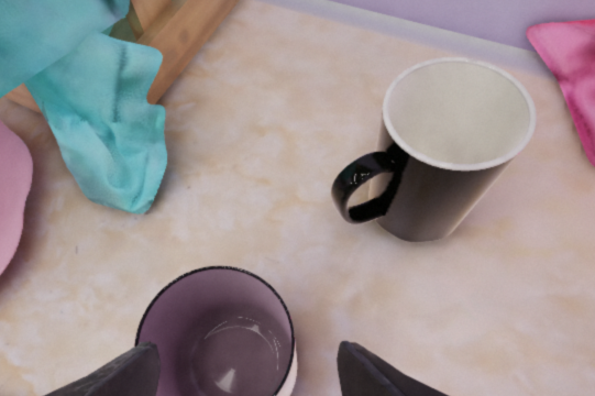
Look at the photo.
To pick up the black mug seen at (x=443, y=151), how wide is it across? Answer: 78 mm
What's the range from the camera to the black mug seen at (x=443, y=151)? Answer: It's 324 mm away.
